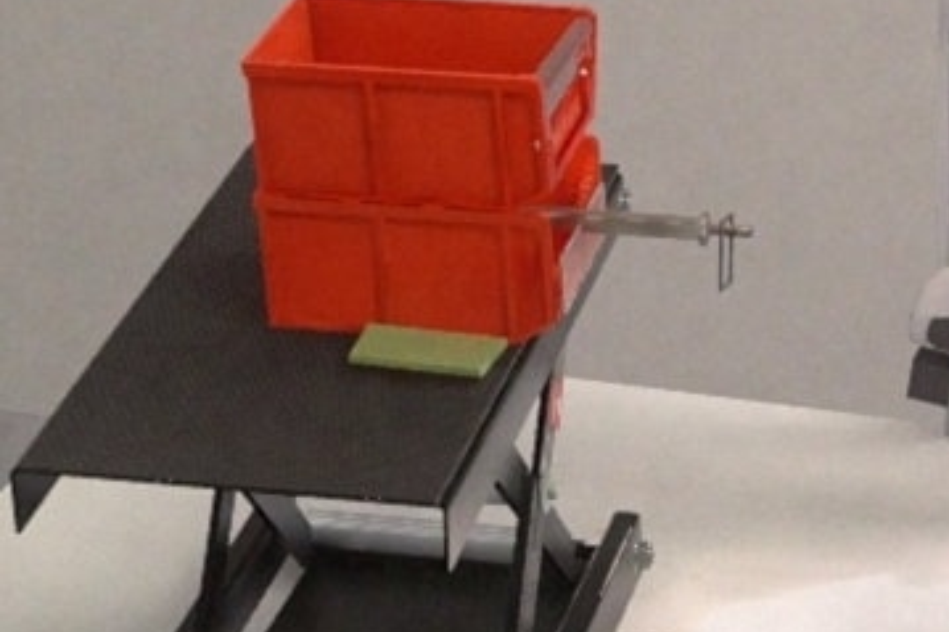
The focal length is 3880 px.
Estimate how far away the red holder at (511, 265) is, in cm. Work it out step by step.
Real size ≈ 16.4 cm
Edges: (264, 257), (560, 279)
Apparent size = √((560 − 264)² + (279 − 257)²) = 297 px
Depth = focal length × real size ÷ apparent size = 3880 × 16.4 ÷ 297 = 214.2 cm
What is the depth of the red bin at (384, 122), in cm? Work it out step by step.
Real size ≈ 19.0 cm
Edges: (248, 88), (594, 111)
Apparent size = √((594 − 248)² + (111 − 88)²) = 347 px
Depth = focal length × real size ÷ apparent size = 3880 × 19.0 ÷ 347 = 212.4 cm
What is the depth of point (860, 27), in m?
3.72
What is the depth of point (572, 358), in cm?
397.9
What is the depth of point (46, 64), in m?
3.99
